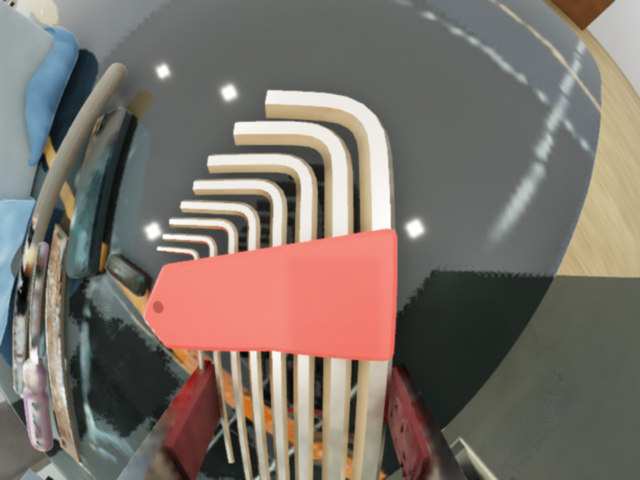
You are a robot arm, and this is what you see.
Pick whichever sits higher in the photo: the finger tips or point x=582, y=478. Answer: The finger tips
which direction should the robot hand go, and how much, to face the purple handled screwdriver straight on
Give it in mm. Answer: Left by 205 mm, down by 44 mm
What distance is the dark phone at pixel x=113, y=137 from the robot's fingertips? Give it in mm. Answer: 173 mm
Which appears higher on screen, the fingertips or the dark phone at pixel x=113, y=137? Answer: The dark phone at pixel x=113, y=137
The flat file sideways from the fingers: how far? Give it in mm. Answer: Left by 186 mm
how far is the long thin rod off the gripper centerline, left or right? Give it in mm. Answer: Left by 136 mm
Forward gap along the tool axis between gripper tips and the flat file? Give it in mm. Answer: 28 mm
